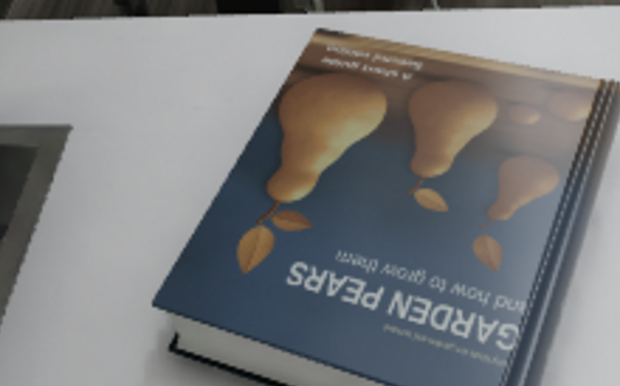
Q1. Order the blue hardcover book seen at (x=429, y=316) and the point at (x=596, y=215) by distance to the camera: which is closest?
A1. blue hardcover book seen at (x=429, y=316)

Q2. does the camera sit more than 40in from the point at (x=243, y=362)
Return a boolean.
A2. false

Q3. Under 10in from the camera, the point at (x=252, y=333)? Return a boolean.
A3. false

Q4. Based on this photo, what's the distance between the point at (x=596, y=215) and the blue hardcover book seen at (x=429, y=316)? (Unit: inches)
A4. 6

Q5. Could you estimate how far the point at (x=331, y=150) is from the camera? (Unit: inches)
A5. 22

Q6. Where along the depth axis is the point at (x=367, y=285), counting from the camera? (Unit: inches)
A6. 19

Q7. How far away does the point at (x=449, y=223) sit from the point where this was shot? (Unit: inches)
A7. 20

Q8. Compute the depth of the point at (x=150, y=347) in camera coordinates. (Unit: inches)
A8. 21

